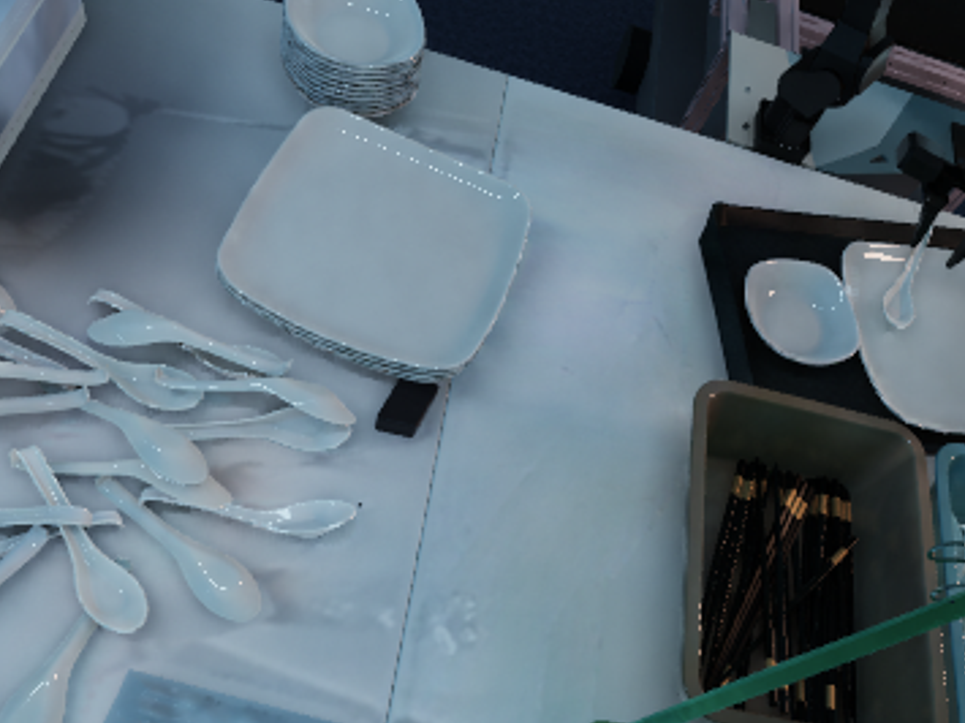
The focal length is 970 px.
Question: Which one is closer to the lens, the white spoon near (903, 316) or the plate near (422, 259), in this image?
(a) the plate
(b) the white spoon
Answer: (a) the plate

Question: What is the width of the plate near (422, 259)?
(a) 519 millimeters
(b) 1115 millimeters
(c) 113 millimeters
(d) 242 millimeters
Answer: (d) 242 millimeters

